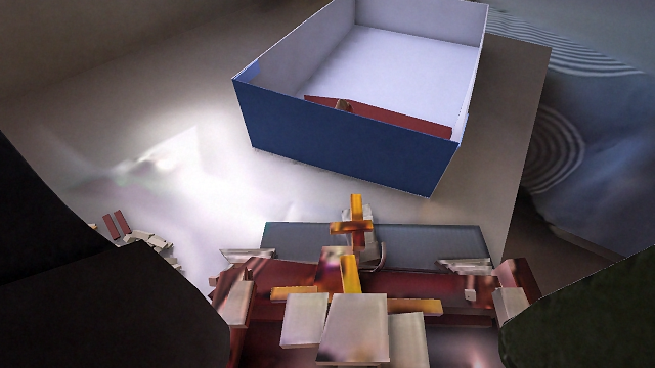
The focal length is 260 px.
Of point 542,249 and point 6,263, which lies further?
point 542,249

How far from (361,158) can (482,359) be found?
173mm

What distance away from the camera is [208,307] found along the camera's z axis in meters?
0.07

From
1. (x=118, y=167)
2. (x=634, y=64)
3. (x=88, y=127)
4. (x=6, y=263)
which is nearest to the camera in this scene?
(x=6, y=263)

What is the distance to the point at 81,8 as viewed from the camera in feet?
1.30

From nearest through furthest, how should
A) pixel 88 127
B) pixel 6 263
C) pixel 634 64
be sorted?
pixel 6 263 → pixel 88 127 → pixel 634 64

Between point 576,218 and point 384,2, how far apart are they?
684 mm

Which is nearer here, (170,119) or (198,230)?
(198,230)

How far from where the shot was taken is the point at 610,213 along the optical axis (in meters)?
0.60

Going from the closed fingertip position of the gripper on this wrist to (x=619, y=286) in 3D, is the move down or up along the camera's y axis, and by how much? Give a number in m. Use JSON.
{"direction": "up", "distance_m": 0.024}

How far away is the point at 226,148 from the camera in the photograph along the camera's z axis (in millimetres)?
297

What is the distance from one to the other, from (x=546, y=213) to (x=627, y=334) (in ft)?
2.69

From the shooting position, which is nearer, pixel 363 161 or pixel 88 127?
pixel 363 161

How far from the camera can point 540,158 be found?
60.9cm

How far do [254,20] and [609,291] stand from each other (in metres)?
0.64

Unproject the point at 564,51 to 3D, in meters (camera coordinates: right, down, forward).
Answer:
(0.476, -0.266, 0.525)

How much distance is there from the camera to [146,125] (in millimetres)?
323

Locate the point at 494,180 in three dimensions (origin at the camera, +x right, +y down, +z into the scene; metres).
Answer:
(0.173, -0.004, 0.269)

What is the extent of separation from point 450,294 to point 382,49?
420mm

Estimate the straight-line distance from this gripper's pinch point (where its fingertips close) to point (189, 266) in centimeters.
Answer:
17.6

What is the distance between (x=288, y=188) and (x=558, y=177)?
0.68 m

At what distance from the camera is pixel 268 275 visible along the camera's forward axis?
17.4 cm

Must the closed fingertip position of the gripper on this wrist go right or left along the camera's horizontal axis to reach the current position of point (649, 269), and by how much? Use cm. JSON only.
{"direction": "right", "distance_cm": 4.3}

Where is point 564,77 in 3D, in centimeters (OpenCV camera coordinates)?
(45.7, -20.6, 50.4)

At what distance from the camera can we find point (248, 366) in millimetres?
162

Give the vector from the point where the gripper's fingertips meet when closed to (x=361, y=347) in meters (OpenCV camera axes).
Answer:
(0.004, 0.026, 0.027)

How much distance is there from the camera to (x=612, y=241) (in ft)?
2.09
